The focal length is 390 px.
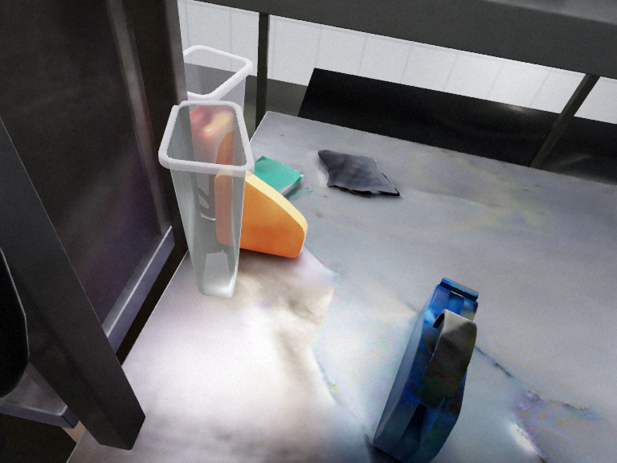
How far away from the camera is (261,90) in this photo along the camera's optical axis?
2008 mm

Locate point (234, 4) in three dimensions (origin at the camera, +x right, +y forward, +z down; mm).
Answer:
(-331, 1735, -1010)

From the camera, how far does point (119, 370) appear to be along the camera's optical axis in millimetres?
337

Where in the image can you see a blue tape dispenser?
(445, 350)

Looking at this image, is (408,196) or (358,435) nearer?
(358,435)

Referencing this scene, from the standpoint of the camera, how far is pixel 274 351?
499mm

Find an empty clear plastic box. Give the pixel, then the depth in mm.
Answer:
(205, 172), 365 mm

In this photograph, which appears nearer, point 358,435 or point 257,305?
point 358,435

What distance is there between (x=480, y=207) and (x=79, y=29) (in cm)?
69.3

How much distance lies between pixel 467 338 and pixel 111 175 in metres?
0.398

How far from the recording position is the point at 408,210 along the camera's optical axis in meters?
0.727

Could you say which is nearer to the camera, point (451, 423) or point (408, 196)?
point (451, 423)

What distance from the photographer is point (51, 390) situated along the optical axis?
38.6cm

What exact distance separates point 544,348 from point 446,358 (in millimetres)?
271

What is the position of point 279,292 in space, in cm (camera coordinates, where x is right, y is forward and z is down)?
(-4.2, 56.3, 8.8)

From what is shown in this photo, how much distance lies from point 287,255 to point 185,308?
0.168 meters

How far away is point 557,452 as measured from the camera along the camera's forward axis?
1.494 ft

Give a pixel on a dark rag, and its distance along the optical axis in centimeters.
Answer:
(355, 178), 75.4 centimeters

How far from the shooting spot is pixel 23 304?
0.695ft

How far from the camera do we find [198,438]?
419 mm
